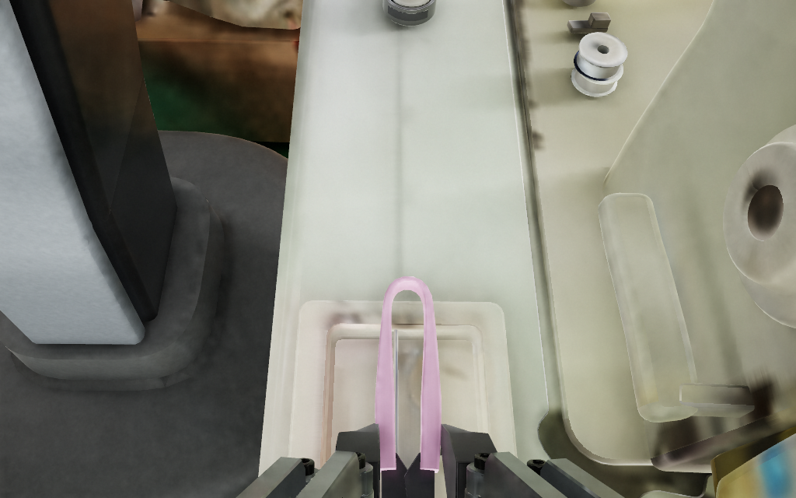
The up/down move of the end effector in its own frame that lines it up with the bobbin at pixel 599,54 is 0.17 m up.
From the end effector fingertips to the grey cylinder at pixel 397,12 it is 0.24 m.
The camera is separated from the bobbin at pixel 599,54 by 0.33 m.
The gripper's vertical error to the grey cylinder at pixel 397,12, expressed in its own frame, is 0.20 m up.
